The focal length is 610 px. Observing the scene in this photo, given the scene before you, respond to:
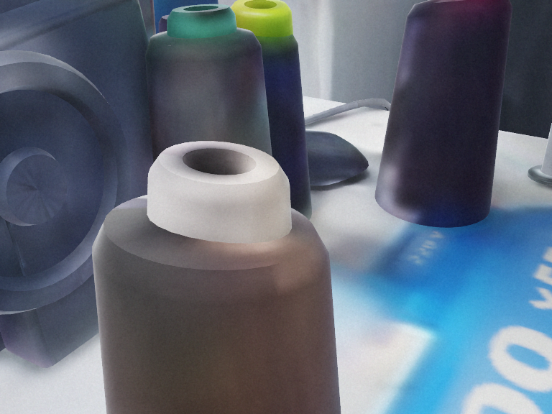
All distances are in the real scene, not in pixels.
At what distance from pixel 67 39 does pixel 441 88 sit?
0.181 m

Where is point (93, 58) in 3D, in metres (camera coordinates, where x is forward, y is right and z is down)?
(0.224, -0.067, -0.055)

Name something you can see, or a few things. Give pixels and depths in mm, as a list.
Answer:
- dark thread cone (453, 138): 313 mm
- cord (325, 113): 491 mm

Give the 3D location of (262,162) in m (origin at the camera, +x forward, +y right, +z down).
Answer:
(0.111, -0.002, -0.008)

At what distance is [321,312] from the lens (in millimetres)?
111

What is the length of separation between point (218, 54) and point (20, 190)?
0.291 ft

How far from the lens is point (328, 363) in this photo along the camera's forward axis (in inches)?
4.60

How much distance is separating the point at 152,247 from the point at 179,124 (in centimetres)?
15.2

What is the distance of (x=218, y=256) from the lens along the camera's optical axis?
0.322ft

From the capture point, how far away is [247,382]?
0.331 ft

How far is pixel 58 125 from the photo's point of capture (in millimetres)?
217

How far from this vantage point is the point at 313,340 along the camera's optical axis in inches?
4.29

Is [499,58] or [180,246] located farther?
[499,58]

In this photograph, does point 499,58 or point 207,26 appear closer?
point 207,26

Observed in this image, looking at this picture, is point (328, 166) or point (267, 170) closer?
point (267, 170)

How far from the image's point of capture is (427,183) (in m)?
0.327

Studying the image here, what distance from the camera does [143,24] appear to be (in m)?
0.242

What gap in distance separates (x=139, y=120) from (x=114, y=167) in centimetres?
2.4
